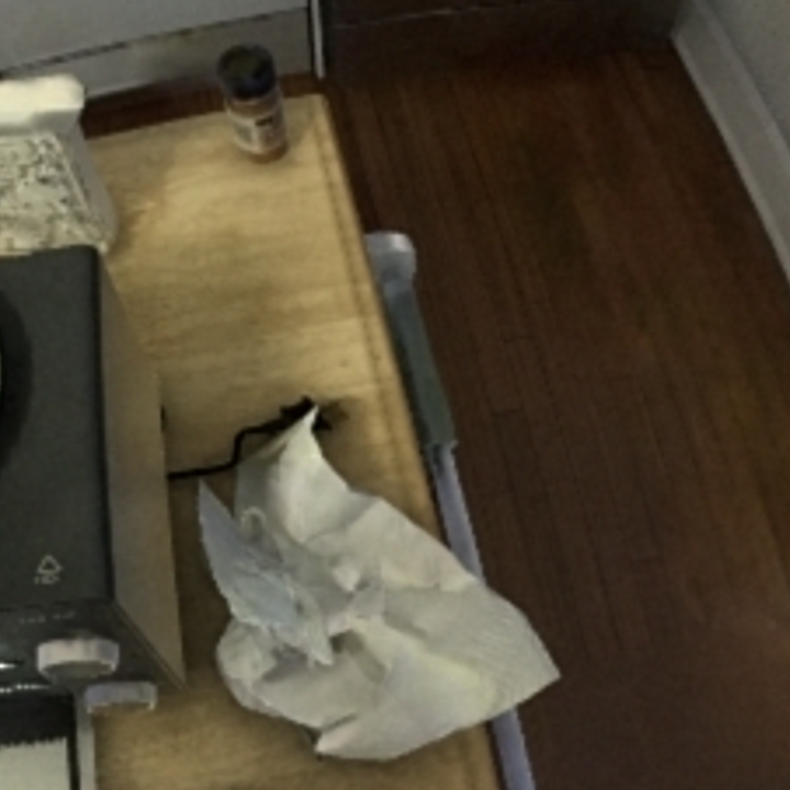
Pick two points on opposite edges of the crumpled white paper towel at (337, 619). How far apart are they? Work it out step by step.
Actual span ~ 17.0 cm
Opposite edges: (248, 708), (426, 531)
Span in pixels = sqrt((426 - 248)**2 + (708 - 531)**2) = 251 px
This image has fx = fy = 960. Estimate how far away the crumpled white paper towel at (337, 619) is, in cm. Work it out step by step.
Depth = focal length * actual span / span in pixels = 960 * 17.0 / 251 = 65.0 cm
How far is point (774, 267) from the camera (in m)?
1.751
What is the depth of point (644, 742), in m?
1.441
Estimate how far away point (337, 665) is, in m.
0.594
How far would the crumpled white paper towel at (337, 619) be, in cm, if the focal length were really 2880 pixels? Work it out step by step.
Depth = focal length * actual span / span in pixels = 2880 * 17.0 / 251 = 195.1 cm
